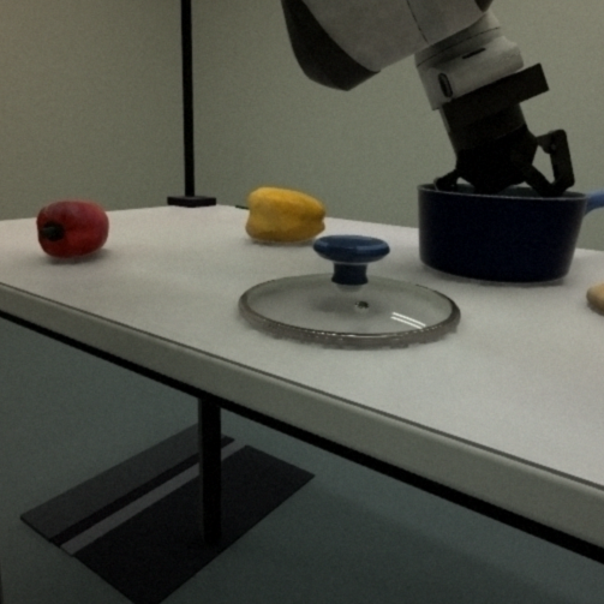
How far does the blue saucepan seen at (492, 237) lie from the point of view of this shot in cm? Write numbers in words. Forty-nine centimetres.
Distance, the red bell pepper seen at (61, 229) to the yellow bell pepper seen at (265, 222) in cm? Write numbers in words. Twenty-three centimetres.
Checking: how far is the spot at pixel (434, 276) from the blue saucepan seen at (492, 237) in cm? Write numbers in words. Seven centimetres.
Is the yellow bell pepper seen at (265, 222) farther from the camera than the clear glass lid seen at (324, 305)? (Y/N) Y.
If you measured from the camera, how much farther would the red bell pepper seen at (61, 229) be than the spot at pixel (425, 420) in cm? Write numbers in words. Twenty-eight centimetres.
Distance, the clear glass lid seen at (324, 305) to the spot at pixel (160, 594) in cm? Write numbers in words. Ninety-seven centimetres.
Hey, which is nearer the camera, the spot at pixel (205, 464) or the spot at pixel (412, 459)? The spot at pixel (412, 459).
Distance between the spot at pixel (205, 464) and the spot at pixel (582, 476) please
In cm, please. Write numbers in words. One hundred five centimetres.
